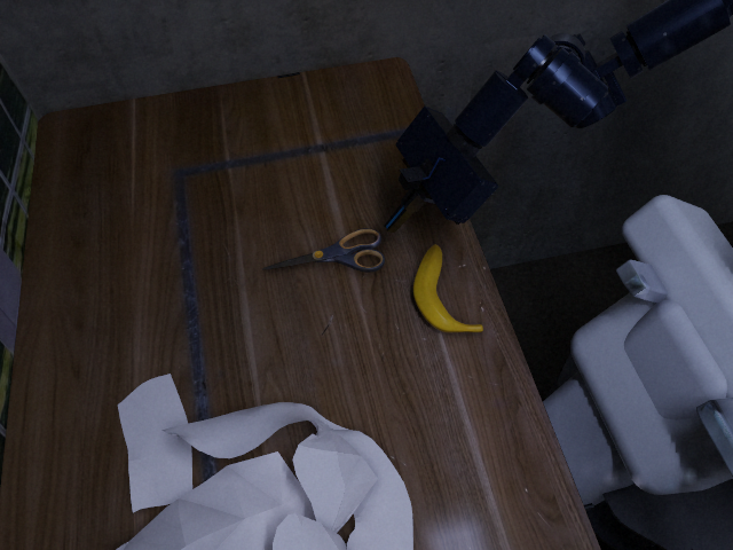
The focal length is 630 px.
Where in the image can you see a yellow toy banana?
(431,312)

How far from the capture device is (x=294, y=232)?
1.063 metres

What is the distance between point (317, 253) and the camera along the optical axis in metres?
1.019

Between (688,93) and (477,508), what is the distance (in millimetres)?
1287

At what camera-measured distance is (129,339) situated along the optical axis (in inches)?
37.57

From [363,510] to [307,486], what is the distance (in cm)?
9.5

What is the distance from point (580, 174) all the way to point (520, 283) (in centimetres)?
41.8

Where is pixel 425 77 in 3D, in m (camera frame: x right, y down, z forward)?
(0.129, -0.433, 1.375)

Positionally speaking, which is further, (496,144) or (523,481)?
(496,144)

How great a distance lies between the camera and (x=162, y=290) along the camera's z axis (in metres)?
1.003

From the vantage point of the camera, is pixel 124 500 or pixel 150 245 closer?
pixel 124 500

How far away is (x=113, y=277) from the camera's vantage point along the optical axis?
1.019 metres

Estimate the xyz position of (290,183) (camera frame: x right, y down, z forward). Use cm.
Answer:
(-13.7, -16.3, 112.4)

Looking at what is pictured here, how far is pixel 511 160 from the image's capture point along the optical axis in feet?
5.430

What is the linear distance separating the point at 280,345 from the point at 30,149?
2.056 feet

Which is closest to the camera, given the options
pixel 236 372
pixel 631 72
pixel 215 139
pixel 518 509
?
pixel 518 509

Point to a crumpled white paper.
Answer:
(262,492)

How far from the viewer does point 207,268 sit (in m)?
1.025

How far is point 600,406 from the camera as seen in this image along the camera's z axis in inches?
43.50
